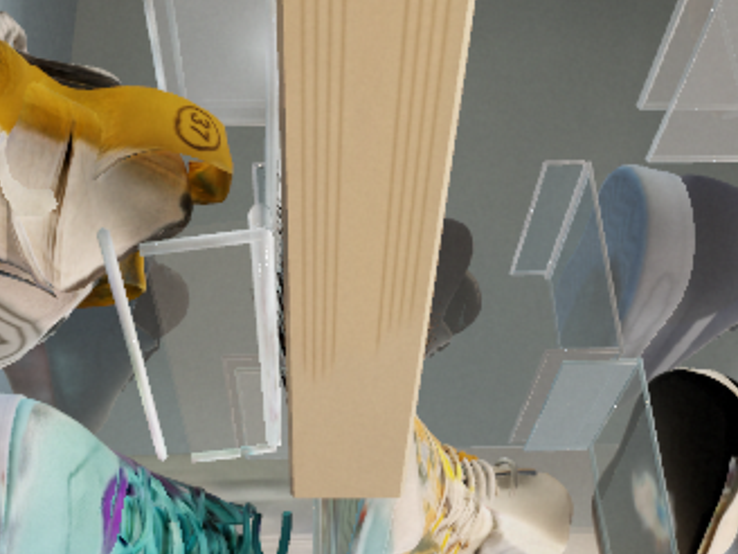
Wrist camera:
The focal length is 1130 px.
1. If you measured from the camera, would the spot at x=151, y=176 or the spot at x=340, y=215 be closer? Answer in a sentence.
Comparing the spot at x=151, y=176 with the spot at x=340, y=215, the nearer to the camera is the spot at x=340, y=215.
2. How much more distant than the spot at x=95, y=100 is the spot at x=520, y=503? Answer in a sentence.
The distance from the camera to the spot at x=520, y=503 exceeds that to the spot at x=95, y=100 by 0.300 m.
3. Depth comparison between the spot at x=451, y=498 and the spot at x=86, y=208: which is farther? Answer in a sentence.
Of the pair the spot at x=451, y=498 and the spot at x=86, y=208, the one farther out is the spot at x=451, y=498.
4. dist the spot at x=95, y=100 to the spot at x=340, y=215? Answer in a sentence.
The spot at x=95, y=100 and the spot at x=340, y=215 are 0.095 m apart.
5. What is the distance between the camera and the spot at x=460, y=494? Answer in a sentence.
The estimated depth of the spot at x=460, y=494 from the camera is 0.552 m.
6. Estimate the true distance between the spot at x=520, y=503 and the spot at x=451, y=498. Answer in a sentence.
The estimated distance from the spot at x=451, y=498 to the spot at x=520, y=503 is 0.062 m.
